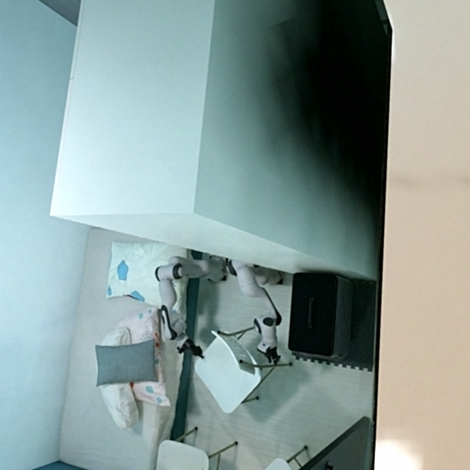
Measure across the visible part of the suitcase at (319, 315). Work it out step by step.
Real size ≈ 46.6 cm
Endpoints: (317, 356), (323, 273)
Size in pixels = √((323 − 317)² + (356 − 273)²) = 83 px
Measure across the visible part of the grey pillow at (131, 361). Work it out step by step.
Real size ≈ 39.7 cm
Endpoints: (97, 364), (154, 360)
Size in pixels = √((154 − 97)² + (364 − 360)²) = 57 px
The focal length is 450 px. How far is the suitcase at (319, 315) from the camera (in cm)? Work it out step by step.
Depth = focal length × real size / size in pixels = 450 × 46.6 / 83 = 252.7 cm
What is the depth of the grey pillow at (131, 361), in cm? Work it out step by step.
Depth = focal length × real size / size in pixels = 450 × 39.7 / 57 = 313.4 cm
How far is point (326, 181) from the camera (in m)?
2.072
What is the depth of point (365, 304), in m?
3.116
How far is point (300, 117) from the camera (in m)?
1.776
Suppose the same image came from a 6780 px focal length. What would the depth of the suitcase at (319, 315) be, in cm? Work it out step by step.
Depth = focal length × real size / size in pixels = 6780 × 46.6 / 83 = 3806.6 cm
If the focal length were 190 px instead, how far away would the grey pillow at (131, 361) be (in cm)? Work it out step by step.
Depth = focal length × real size / size in pixels = 190 × 39.7 / 57 = 132.3 cm
